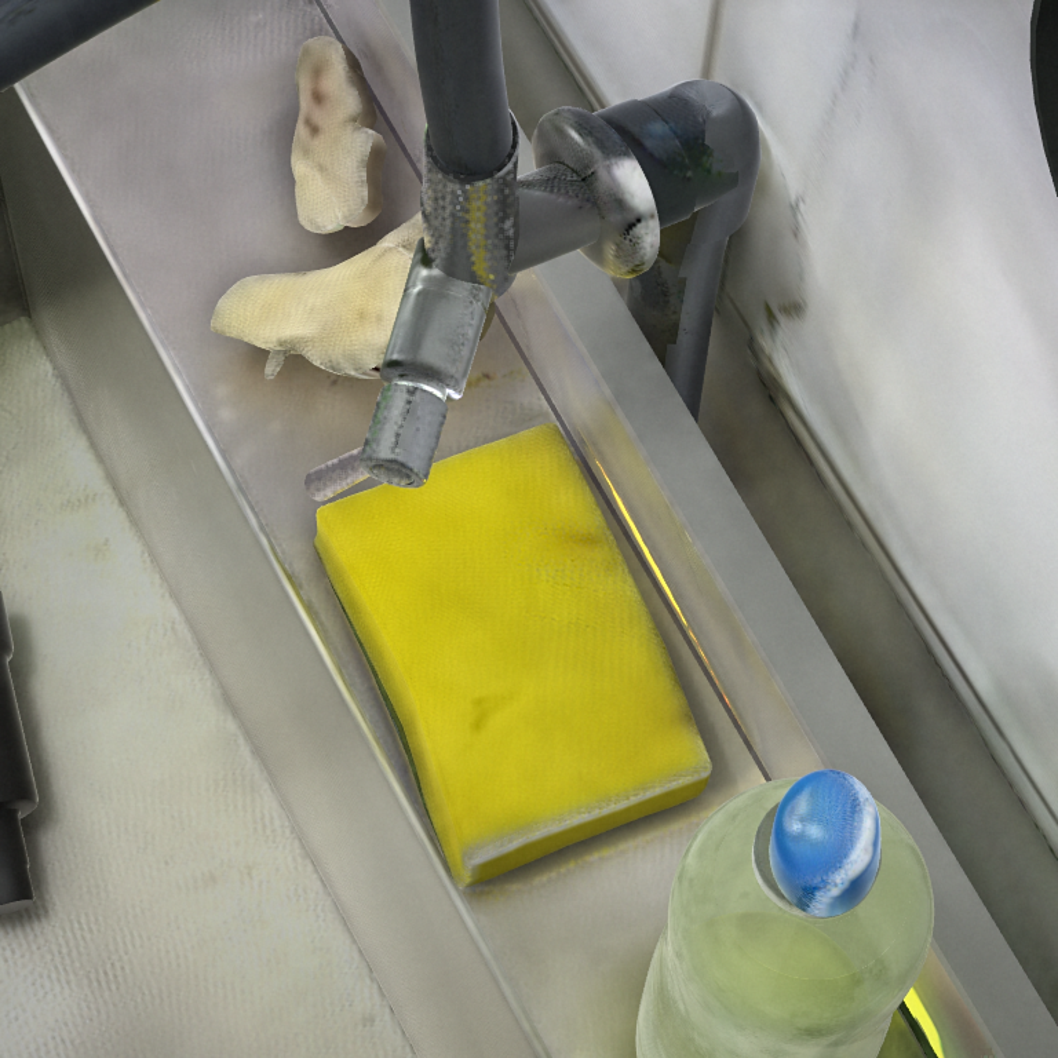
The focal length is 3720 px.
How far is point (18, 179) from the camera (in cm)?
124.2
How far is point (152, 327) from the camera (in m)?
1.118
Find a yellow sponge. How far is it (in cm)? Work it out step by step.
Position in the image: (488, 672)
Edge pixels: (385, 703), (641, 596)
Size in the image = √((641 - 385)² + (703 - 596)²) = 277 px
Actual size ≈ 8.1 cm
Depth = focal length · actual size / size in the image = 3720 · 8.1 / 277 = 108.8 cm
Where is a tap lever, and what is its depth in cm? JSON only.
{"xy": [420, 412], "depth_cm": 93.1}
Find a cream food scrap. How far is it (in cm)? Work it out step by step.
Position in the image: (329, 123)
Edge pixels: (335, 231), (344, 44)
Size in the image = √((344 - 335)² + (231 - 44)²) = 187 px
Actual size ≈ 5.7 cm
Depth = focal length · actual size / size in the image = 3720 · 5.7 / 187 = 113.4 cm
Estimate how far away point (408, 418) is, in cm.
92.9
